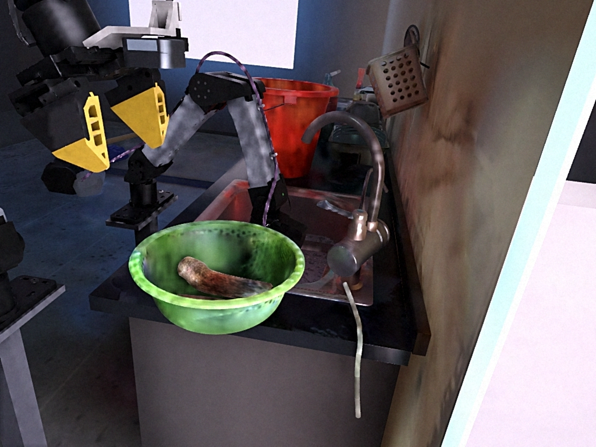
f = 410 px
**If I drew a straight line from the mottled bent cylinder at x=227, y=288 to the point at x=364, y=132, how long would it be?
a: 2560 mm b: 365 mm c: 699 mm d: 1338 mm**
b

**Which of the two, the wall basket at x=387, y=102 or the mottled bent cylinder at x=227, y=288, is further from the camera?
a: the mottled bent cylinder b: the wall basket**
b

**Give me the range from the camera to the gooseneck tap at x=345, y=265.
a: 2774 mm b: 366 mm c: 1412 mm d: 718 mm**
d

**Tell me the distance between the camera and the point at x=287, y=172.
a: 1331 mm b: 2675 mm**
a

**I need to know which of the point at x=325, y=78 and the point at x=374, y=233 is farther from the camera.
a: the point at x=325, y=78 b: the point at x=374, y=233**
a

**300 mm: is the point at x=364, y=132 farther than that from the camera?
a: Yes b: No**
a

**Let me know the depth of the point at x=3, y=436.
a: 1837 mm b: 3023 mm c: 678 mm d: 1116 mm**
c

